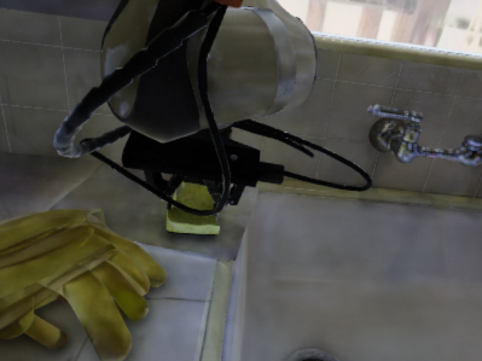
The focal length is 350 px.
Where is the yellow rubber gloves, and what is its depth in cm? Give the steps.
Pixel: (67, 256)
Opposite edges: (35, 340), (60, 209)
Apparent size = sqrt((60 - 35)^2 + (340 - 209)^2) = 133 px
Real size: about 15.2 cm
Depth = focal length * real size / apparent size = 350 * 15.2 / 133 = 40.0 cm
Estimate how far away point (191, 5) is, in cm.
19.3
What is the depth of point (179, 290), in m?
0.410
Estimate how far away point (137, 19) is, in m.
0.214
